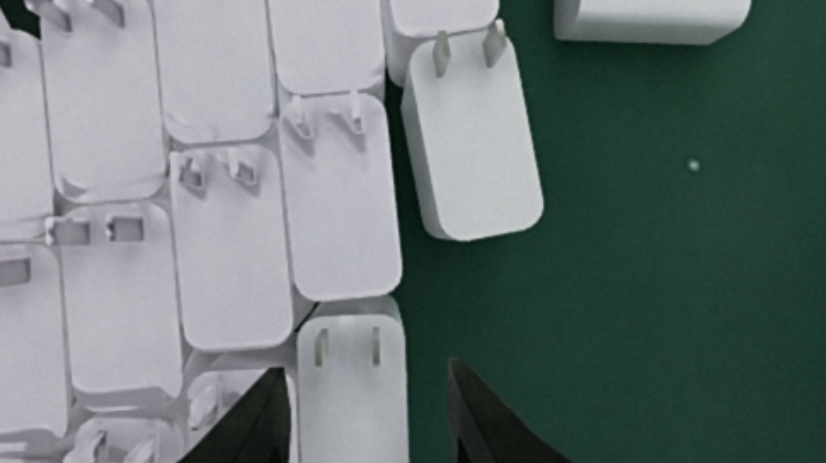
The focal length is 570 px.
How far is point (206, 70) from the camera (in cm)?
14.0
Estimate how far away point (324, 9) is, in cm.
14.1
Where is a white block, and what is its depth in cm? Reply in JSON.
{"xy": [114, 327], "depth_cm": 14.0}
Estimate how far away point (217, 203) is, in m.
0.141
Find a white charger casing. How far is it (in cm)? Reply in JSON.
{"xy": [348, 445], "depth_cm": 14.3}
